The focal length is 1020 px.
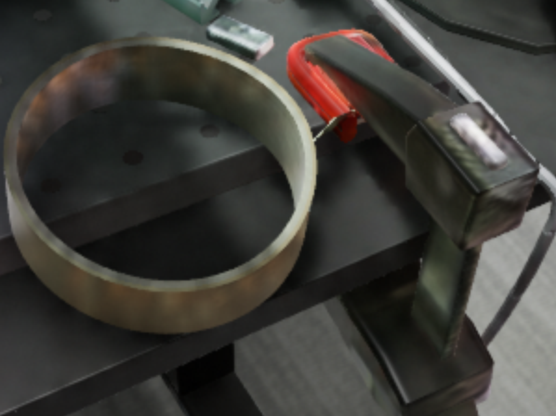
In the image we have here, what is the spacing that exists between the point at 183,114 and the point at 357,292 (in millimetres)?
87

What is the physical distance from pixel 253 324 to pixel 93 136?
0.076 metres

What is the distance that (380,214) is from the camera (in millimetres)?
315

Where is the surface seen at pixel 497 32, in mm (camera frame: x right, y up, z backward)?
(81, 65, -371)

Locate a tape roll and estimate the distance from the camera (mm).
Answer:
(209, 298), 270 mm

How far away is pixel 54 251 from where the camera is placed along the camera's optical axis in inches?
10.41

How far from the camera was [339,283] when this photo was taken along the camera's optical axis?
30.9cm

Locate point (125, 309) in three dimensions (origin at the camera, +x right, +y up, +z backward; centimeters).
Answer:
(-4.0, -2.7, -27.3)

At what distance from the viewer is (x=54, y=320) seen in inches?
11.28

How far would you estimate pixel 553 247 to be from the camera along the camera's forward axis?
4.660ft

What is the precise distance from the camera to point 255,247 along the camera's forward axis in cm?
30.5

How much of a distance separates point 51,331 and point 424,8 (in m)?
0.186

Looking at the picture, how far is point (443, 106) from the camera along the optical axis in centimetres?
29.1

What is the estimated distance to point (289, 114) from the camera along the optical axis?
0.296 m

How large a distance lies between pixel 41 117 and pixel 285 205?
0.248 feet
